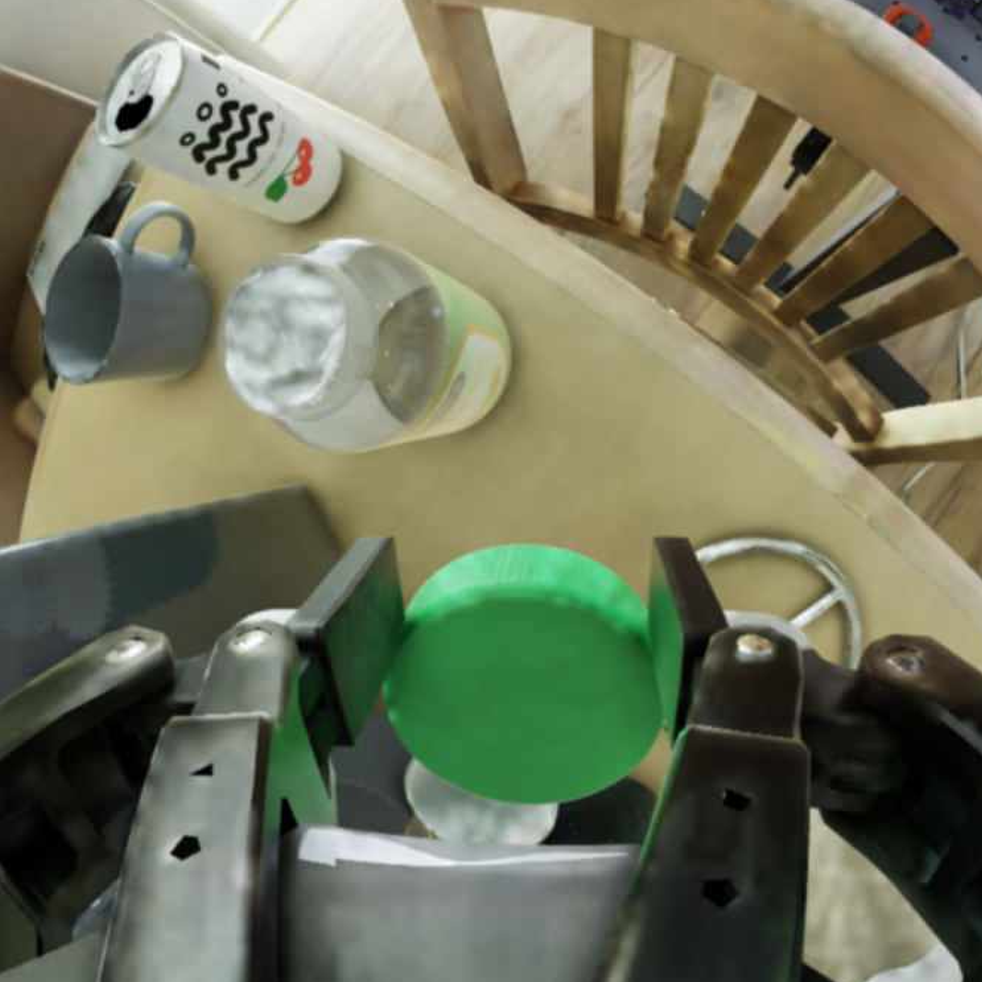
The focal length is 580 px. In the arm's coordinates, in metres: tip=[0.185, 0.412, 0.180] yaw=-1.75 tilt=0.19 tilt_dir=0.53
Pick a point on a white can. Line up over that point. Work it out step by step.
White can: at (248, 131)
Where the gripper would land: (596, 465)
Gap right in the picture ~ -0.148 m
Gap up in the picture ~ 0.162 m
Picture right, in the arm's axes = (cos(yaw), sin(yaw)) = (cos(-1.75), sin(-1.75)) = (-0.178, -0.984)
Picture up, in the arm's axes = (-sin(yaw), cos(yaw)) = (0.984, -0.178)
Move = gap right * picture right + gap up * picture up = -0.148 * (-0.178, -0.984) + 0.162 * (0.984, -0.178) = (0.186, 0.117) m
Target = tip + move = (0.185, 0.412) + (0.186, 0.117) = (0.371, 0.529) m
Length of the move = sqrt(0.186**2 + 0.117**2) = 0.220 m
Lined up to begin with (within 0.02 m)? 0.220 >= 0.02, so no
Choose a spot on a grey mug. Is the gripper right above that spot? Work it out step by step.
Grey mug: at (109, 327)
Where the gripper would land: (596, 465)
Gap right in the picture ~ -0.324 m
Gap up in the picture ~ 0.095 m
Picture right, in the arm's axes = (cos(yaw), sin(yaw)) = (cos(-1.75), sin(-1.75)) = (-0.178, -0.984)
Picture up, in the arm's axes = (-sin(yaw), cos(yaw)) = (0.984, -0.178)
Move = gap right * picture right + gap up * picture up = -0.324 * (-0.178, -0.984) + 0.095 * (0.984, -0.178) = (0.151, 0.302) m
Target = tip + move = (0.185, 0.412) + (0.151, 0.302) = (0.336, 0.714) m
Length of the move = sqrt(0.151**2 + 0.302**2) = 0.338 m
Lined up (within 0.02 m)? 0.338 >= 0.02, so no
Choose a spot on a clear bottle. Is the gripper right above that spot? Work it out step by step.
Clear bottle: at (379, 321)
Where the gripper would land: (596, 465)
Gap right in the picture ~ -0.058 m
Gap up in the picture ~ 0.060 m
Picture right, in the arm's axes = (cos(yaw), sin(yaw)) = (cos(-1.75), sin(-1.75)) = (-0.178, -0.984)
Picture up, in the arm's axes = (-sin(yaw), cos(yaw)) = (0.984, -0.178)
Move = gap right * picture right + gap up * picture up = -0.058 * (-0.178, -0.984) + 0.060 * (0.984, -0.178) = (0.069, 0.046) m
Target = tip + move = (0.185, 0.412) + (0.069, 0.046) = (0.254, 0.458) m
Length of the move = sqrt(0.069**2 + 0.046**2) = 0.083 m
Lined up (within 0.02 m)? 0.083 >= 0.02, so no
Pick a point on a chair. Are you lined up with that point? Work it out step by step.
Chair: at (731, 25)
Where the gripper would land: (596, 465)
Gap right in the picture ~ 0.065 m
Gap up in the picture ~ 0.204 m
Picture right, in the arm's axes = (cos(yaw), sin(yaw)) = (cos(-1.75), sin(-1.75)) = (-0.178, -0.984)
Picture up, in the arm's axes = (-sin(yaw), cos(yaw)) = (0.984, -0.178)
Move = gap right * picture right + gap up * picture up = 0.065 * (-0.178, -0.984) + 0.204 * (0.984, -0.178) = (0.189, -0.100) m
Target = tip + move = (0.185, 0.412) + (0.189, -0.100) = (0.374, 0.312) m
Length of the move = sqrt(0.189**2 + (-0.100)**2) = 0.214 m
Lined up (within 0.02 m)? 0.214 >= 0.02, so no
